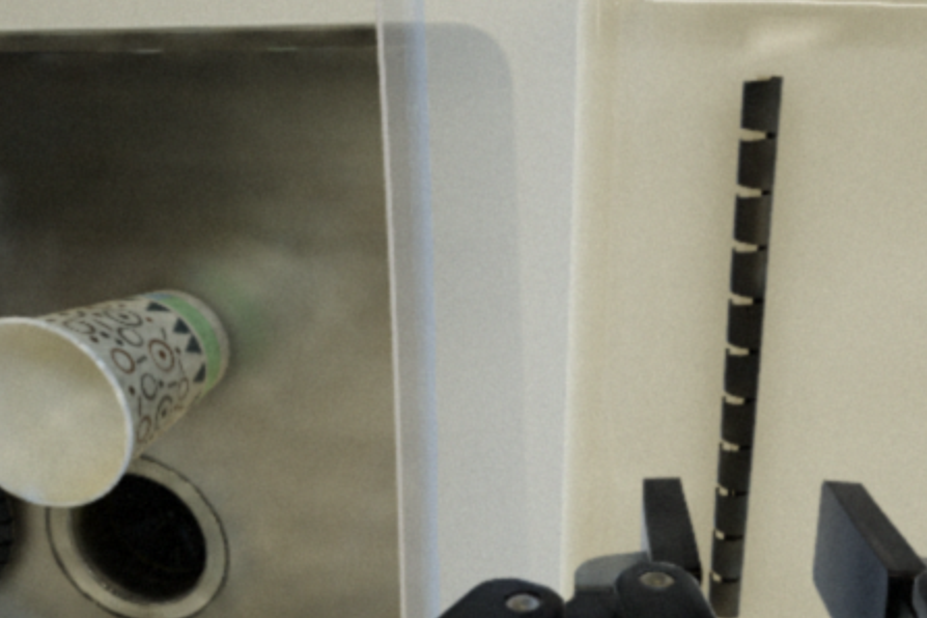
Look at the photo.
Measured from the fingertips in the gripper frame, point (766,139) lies 0.020 m to the right, 0.068 m up and 0.100 m forward.
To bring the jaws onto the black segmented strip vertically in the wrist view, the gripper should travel 0.016 m up.
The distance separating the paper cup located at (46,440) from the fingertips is 0.391 m.
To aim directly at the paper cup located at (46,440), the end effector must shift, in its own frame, down.
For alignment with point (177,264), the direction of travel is left.
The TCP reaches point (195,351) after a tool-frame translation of 0.224 m to the left, 0.039 m down and 0.284 m forward.
